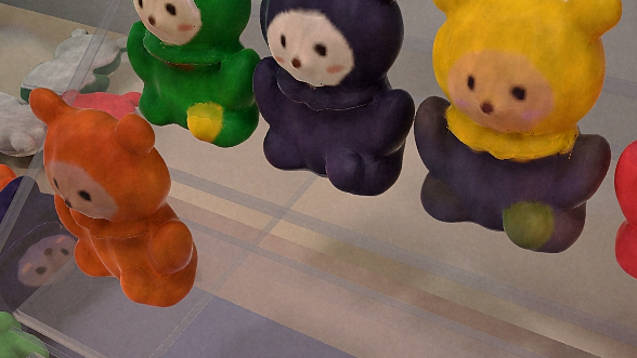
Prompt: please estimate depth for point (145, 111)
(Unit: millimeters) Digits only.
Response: 211

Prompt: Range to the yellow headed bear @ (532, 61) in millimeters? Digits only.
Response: 140

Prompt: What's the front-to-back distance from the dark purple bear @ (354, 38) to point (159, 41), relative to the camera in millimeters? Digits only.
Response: 35

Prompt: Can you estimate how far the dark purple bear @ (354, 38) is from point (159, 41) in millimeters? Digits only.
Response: 59

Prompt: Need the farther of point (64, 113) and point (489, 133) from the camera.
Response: point (64, 113)

